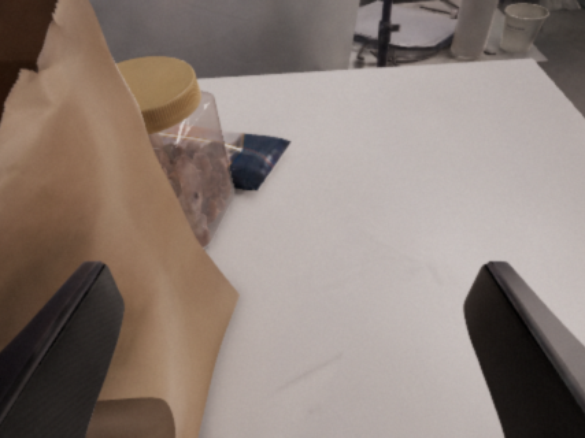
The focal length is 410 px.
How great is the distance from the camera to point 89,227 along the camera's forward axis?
0.476 feet

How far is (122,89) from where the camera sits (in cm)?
20.1

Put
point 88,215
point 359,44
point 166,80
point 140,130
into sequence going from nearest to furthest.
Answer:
point 88,215, point 140,130, point 166,80, point 359,44

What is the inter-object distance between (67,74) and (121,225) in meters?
0.070

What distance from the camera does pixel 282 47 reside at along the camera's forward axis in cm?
92.9

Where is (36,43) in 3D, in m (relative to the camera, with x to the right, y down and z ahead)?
(-0.134, -0.092, 0.213)

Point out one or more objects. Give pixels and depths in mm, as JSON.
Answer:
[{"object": "paper cup", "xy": [525, 19], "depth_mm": 870}]

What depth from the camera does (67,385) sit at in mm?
93

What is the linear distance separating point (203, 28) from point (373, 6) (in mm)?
460

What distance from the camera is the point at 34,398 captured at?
8.2cm

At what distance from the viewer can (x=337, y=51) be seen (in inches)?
32.93

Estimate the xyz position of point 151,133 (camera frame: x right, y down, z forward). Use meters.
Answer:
(-0.108, -0.065, 0.313)

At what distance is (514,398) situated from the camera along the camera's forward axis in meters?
0.097

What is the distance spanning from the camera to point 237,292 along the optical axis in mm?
366

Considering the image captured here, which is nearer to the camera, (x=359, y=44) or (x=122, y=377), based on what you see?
(x=122, y=377)

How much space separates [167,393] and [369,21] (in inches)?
40.74

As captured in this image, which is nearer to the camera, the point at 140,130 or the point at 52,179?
the point at 52,179

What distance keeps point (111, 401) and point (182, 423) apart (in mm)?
116
